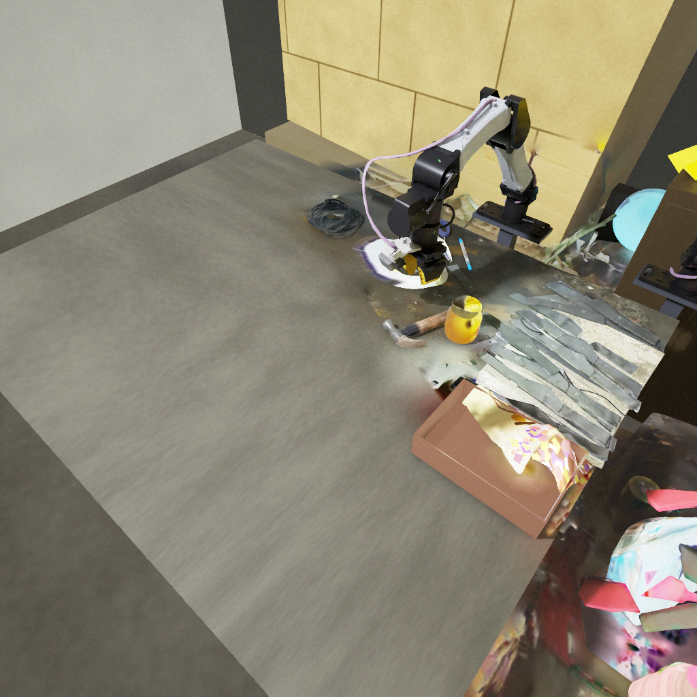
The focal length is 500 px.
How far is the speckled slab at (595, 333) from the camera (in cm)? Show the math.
Real size ≈ 24.0 cm
Endpoints: (557, 309), (653, 371)
Size in pixels = √((653 - 557)² + (371 - 309)²) = 114 px
Distance from the camera = focal length × real size / size in pixels = 500 × 24.0 / 114 = 105.3 cm
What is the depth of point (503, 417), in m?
0.91
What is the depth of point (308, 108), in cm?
216.0
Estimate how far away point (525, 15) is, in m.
1.42
